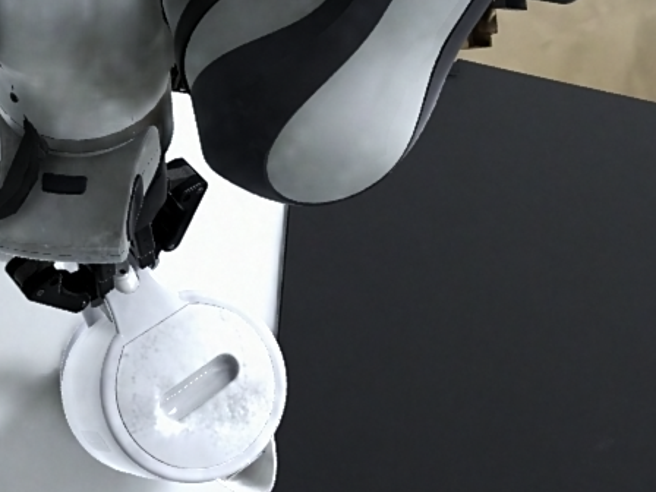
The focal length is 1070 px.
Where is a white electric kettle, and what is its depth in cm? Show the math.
Location: (144, 369)
Endpoints: (154, 478), (206, 290)
Apparent size = √((206 − 154)² + (478 − 290)²) = 195 px
Real size ≈ 12.2 cm
Depth = focal length × real size ÷ apparent size = 1070 × 12.2 ÷ 195 = 66.9 cm
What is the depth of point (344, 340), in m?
0.933
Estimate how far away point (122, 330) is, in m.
0.671
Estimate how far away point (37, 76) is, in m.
0.473
